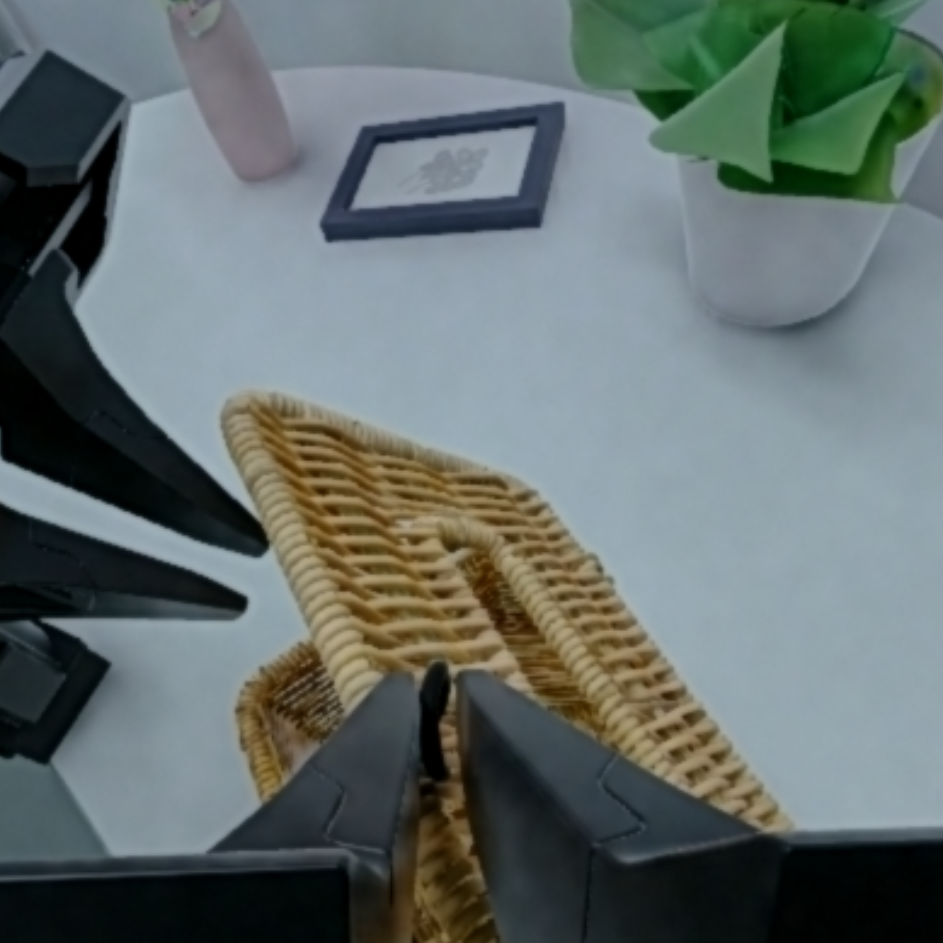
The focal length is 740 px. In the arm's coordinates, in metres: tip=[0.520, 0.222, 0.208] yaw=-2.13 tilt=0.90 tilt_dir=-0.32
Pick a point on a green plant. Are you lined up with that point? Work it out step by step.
Green plant: at (740, 98)
Spot straight below the gripper: (555, 881)
Offset right in the image ≈ 0.109 m
Offset up in the image ≈ 0.227 m
Image right, in the arm's axes = (cos(yaw), sin(yaw)) = (cos(-2.13), sin(-2.13)) = (-0.531, -0.848)
Image up, in the arm's axes = (-sin(yaw), cos(yaw)) = (0.848, -0.531)
Move = offset right × image right + offset up × image up = 0.109 × (-0.531, -0.848) + 0.227 × (0.848, -0.531) = (0.135, -0.213) m
Goal = tip + move = (0.520, 0.222) + (0.135, -0.213) = (0.655, 0.009) m
Length of the move = √(0.135² + (-0.213)²) = 0.252 m
Lined up (within 0.02 m)? 0.252 ≥ 0.02, so no
